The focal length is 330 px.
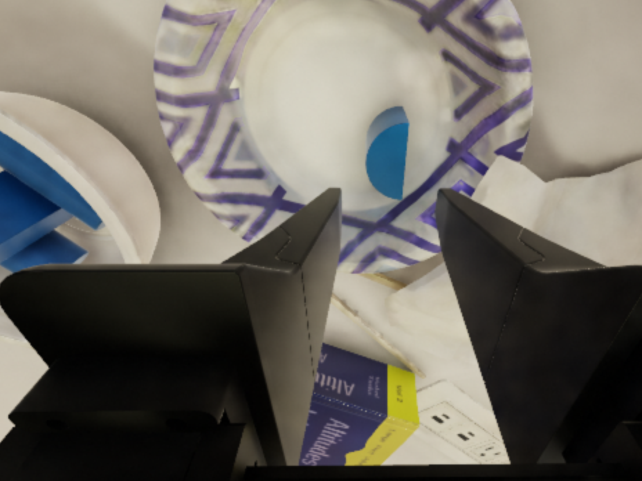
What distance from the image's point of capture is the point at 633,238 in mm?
153

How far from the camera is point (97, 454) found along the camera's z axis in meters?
0.045

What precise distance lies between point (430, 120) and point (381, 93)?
0.028 meters

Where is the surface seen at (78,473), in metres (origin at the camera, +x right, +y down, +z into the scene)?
(-0.026, 0.026, 0.044)

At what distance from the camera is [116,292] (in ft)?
0.138

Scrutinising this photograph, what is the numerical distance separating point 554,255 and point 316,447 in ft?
0.882

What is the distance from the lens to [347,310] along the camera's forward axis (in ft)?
0.783

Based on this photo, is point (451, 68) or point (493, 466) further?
point (451, 68)

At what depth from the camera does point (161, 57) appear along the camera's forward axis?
0.416 feet

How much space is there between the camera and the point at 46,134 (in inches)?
5.92

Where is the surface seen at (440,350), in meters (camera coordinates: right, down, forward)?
(0.093, 0.082, 0.248)

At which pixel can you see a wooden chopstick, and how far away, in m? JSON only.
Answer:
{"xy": [336, 300], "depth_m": 0.235}

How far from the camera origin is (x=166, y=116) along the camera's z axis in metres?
0.141

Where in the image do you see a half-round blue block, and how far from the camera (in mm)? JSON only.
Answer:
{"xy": [389, 165], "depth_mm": 139}

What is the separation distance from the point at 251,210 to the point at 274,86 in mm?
62

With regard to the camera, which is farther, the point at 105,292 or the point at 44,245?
the point at 44,245

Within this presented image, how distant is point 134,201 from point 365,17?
141mm

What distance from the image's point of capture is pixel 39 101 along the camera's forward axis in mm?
170

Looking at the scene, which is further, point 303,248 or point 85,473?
point 303,248
